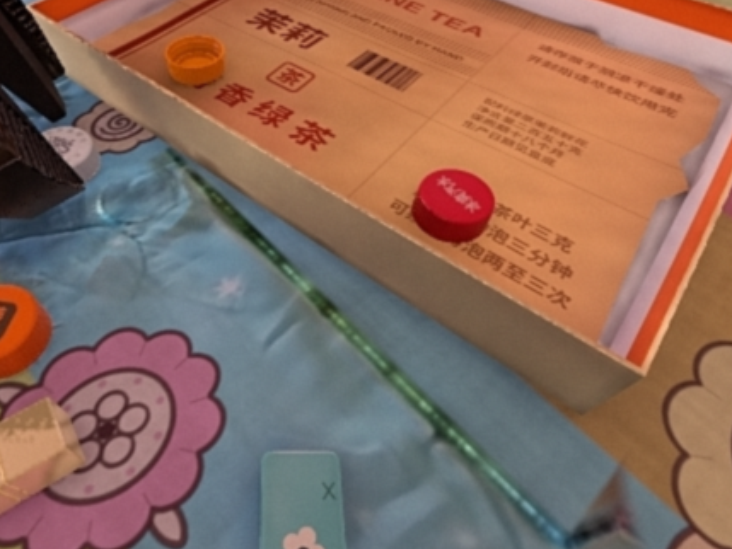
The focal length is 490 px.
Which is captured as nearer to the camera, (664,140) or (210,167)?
(210,167)

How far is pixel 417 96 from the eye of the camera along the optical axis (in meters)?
0.26

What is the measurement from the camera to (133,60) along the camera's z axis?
0.807 ft

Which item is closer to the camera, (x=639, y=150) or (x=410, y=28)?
(x=639, y=150)

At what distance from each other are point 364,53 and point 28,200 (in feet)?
0.64

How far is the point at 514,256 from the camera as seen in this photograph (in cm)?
20.6

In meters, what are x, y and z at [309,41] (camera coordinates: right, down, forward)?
(-0.034, -0.136, 0.274)

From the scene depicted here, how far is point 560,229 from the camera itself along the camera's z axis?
0.22 metres

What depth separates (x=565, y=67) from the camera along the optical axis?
28.5 cm

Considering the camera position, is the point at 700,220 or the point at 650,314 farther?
the point at 700,220

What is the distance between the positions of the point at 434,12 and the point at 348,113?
0.12 meters

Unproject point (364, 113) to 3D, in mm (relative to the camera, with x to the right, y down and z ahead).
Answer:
(-3, -82, 244)

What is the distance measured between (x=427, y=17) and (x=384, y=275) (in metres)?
0.20

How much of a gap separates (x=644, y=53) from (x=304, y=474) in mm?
301

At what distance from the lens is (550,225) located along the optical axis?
21.8cm

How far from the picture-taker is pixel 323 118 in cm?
23.8

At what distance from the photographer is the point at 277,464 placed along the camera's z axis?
0.14 meters
